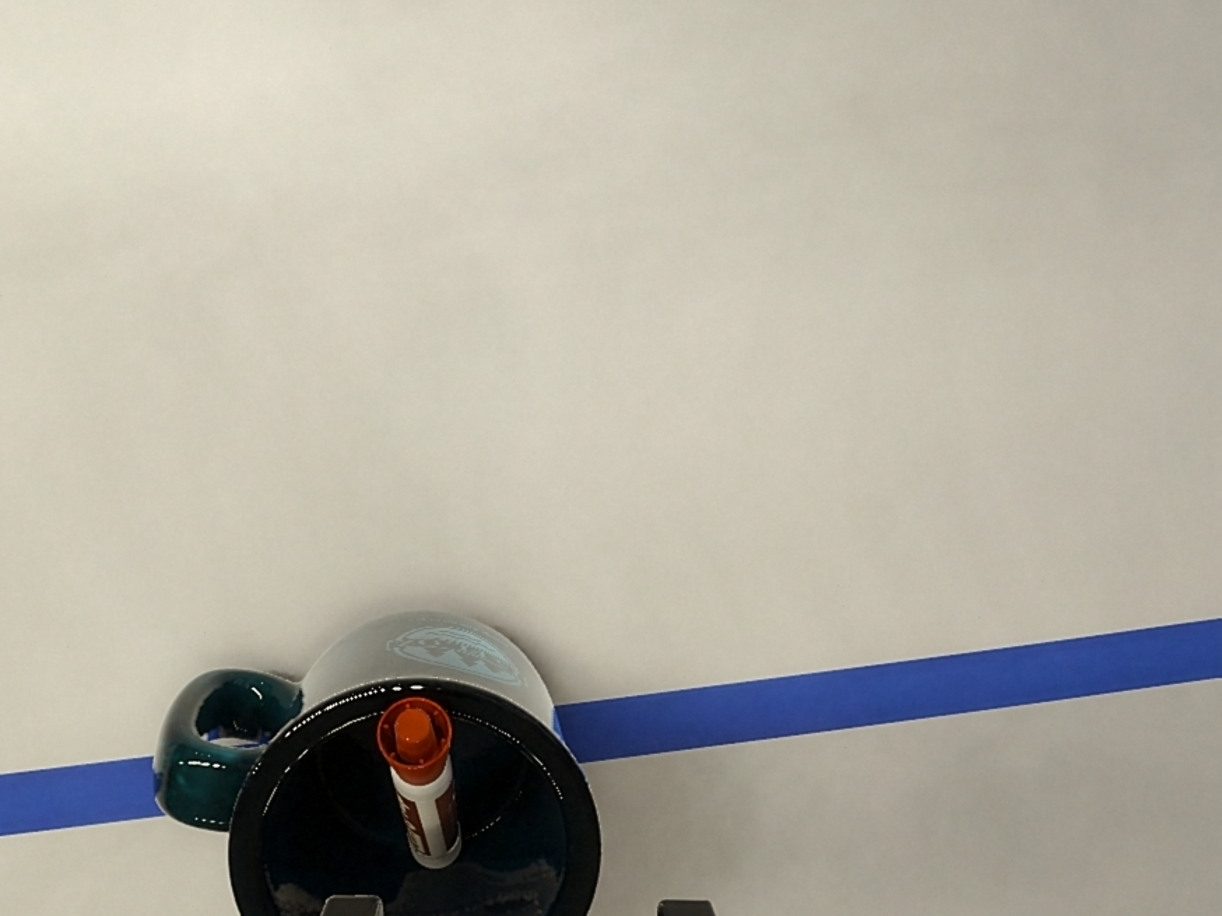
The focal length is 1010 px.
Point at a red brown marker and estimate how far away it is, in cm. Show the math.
Position in the image: (434, 842)
Edge pixels: (404, 819), (456, 809)
Size in the image = sqrt((456 - 404)^2 + (819 - 809)^2) = 53 px
True size: about 1.7 cm
Distance from the camera = focal length * true size / size in the image = 1010 * 1.7 / 53 = 32.4 cm
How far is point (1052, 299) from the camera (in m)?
0.353
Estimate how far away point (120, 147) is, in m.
0.326
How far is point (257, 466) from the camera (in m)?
0.349
